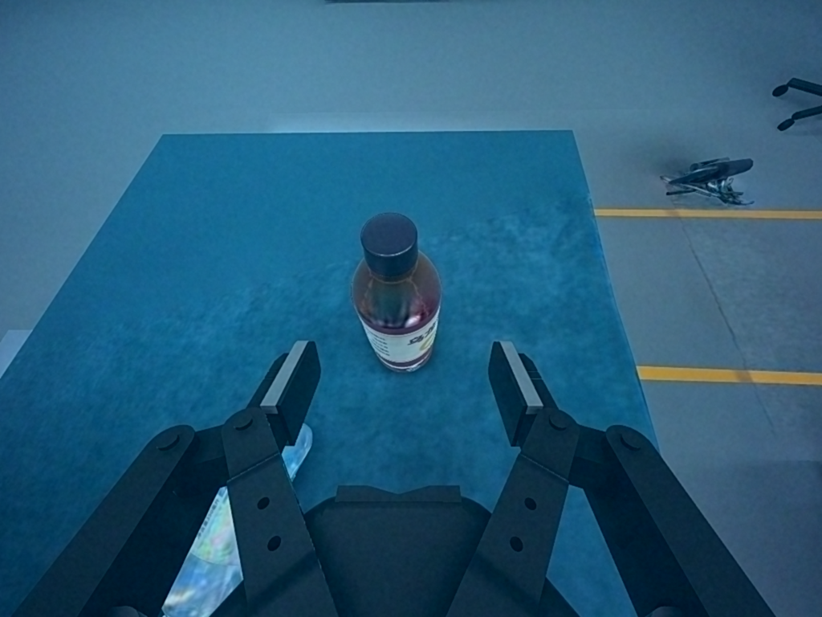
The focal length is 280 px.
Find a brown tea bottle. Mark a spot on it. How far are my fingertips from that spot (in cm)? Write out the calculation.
Where the fingertips would meet: pixel (404, 351), depth ≈ 13.3 cm
Brown tea bottle: pixel (404, 334), depth ≈ 19.6 cm
Ahead = object depth - fingertip depth = 19.6 - 13.3 = 6.3 cm
Right of the fingertips ≈ -0.1 cm
Down from the fingertips ≈ -0.2 cm
Distance = sqrt(ahead^2 + right^2 + down^2) = sqrt(6.3^2 + (-0.1)^2 + (-0.2)^2) = 6.3 cm
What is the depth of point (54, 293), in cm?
119.8
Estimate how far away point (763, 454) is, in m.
0.909
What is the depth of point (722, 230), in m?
1.302
